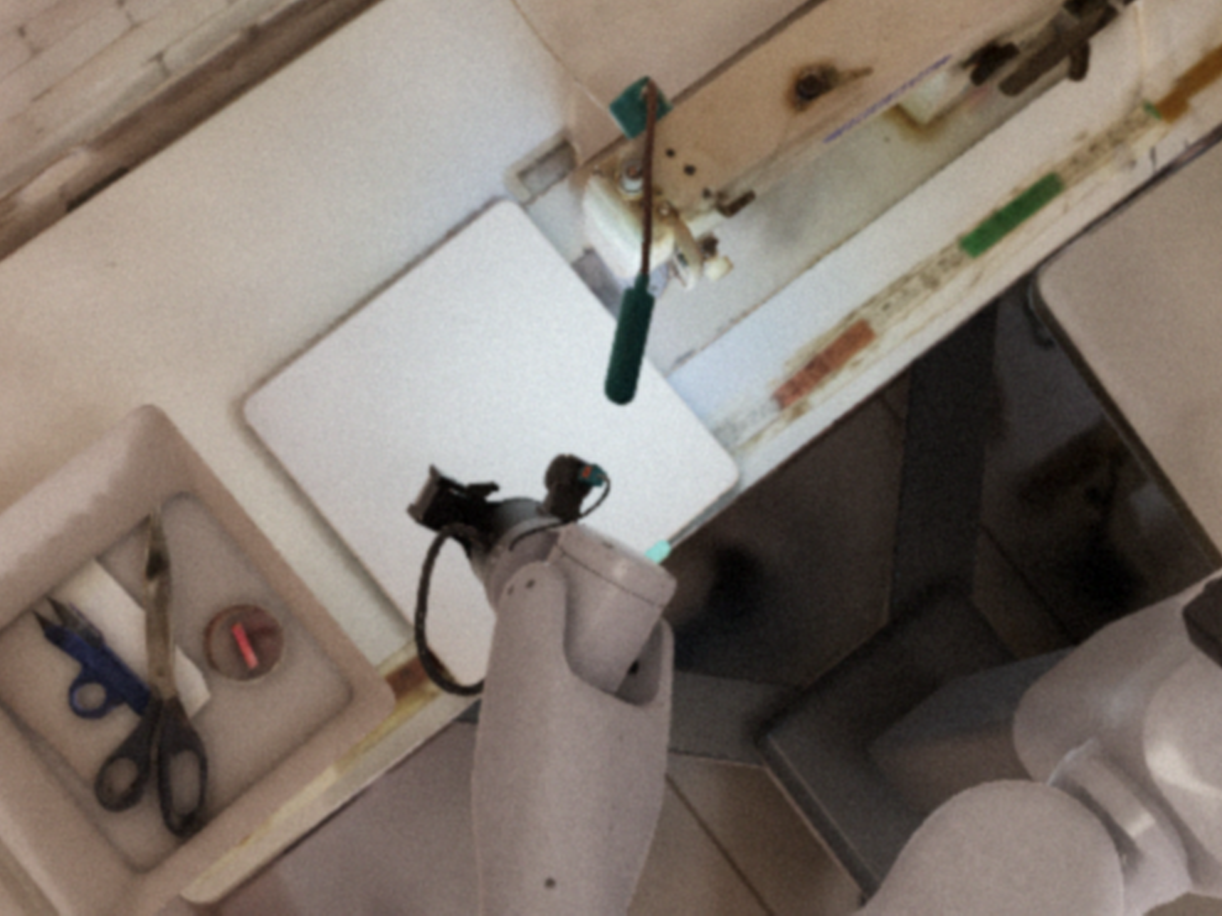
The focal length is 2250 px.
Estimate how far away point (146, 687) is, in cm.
168.6
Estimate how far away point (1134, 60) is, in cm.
187.6
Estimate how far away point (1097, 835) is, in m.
1.192
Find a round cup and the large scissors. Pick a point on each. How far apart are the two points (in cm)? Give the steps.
Round cup: pixel (228, 665), depth ≈ 171.2 cm
Large scissors: pixel (161, 598), depth ≈ 167.5 cm
Gap across the image ≈ 7.0 cm
Depth gap = 171.2 - 167.5 = 3.7 cm
Total distance = sqrt(gap across the image^2 + depth gap^2) = sqrt(7.0^2 + 3.7^2) = 7.9 cm
